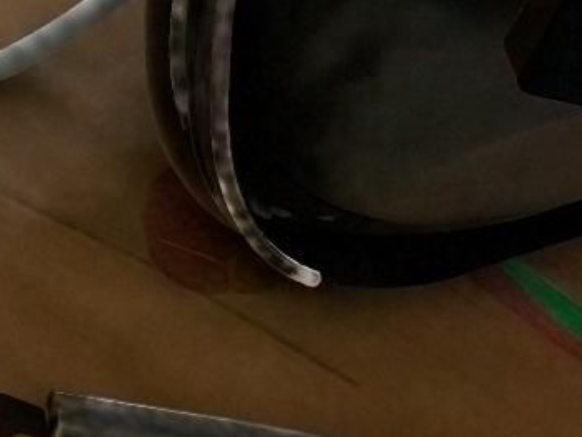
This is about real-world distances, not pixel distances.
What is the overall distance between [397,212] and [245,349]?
26 millimetres

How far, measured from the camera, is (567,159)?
0.660m

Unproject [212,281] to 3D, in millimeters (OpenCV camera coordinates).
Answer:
(-10, 8, 649)

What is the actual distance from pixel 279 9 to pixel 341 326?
0.152ft

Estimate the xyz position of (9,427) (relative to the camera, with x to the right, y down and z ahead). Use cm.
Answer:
(-3.3, 2.4, 61.2)

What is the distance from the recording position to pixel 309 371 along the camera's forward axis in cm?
64.4

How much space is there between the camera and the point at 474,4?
0.631 m

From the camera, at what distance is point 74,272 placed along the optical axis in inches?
25.16

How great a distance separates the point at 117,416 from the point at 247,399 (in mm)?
25

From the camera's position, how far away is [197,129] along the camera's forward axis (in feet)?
2.089

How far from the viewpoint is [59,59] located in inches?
26.39

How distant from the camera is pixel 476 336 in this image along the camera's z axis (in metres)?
0.664

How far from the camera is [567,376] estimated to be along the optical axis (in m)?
0.666

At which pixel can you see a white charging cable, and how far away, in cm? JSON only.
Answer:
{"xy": [10, 65], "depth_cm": 65.9}

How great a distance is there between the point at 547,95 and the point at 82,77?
0.111m
